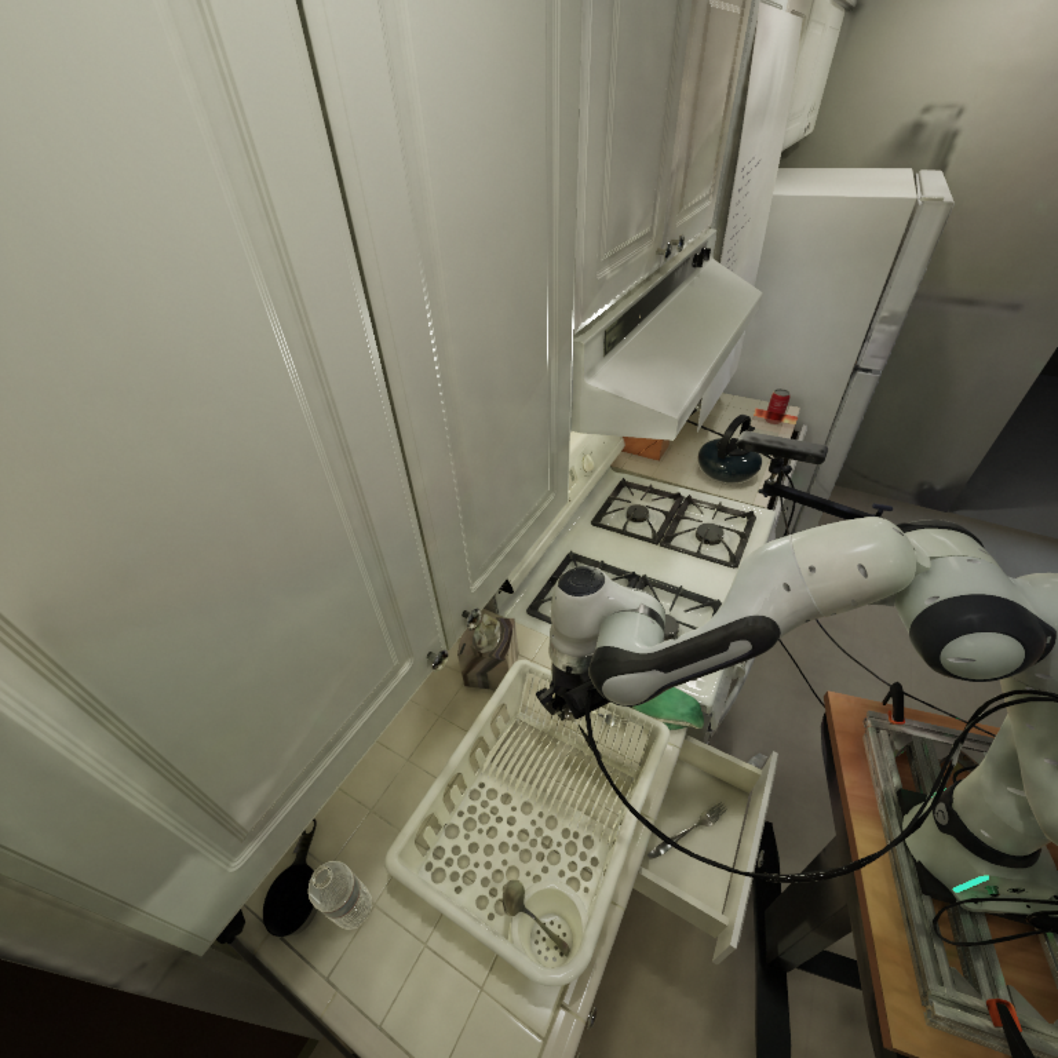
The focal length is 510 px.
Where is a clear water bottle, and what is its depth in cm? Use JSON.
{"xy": [340, 894], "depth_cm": 74.9}
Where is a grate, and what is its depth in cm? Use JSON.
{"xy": [532, 606], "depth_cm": 134.3}
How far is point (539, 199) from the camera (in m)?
0.551
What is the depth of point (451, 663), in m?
1.225
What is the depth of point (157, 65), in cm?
24.1
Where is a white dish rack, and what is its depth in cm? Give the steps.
Pixel: (407, 858)
Opposite edges: (446, 762), (618, 877)
Size in pixels = √((618 - 446)² + (877 - 762)²) = 207 px
Real size ≈ 34.2 cm
Distance = focal length · real size / size in pixels = 510 · 34.2 / 207 = 84.3 cm
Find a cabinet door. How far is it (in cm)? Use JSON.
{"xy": [474, 95], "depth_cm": 42.2}
